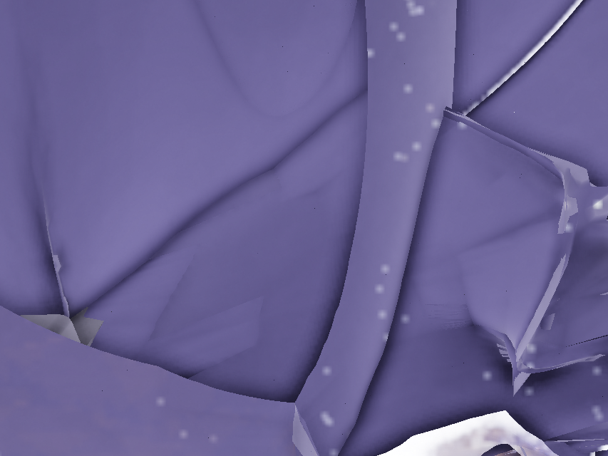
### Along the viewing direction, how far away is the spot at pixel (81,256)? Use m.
0.033 metres

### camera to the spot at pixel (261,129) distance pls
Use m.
0.044 metres

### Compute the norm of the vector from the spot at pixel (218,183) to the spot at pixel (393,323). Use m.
0.032 metres

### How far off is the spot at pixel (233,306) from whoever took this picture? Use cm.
3.2 centimetres

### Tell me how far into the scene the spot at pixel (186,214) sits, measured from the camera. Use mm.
44 millimetres

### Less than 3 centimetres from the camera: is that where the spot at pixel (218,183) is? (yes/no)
no

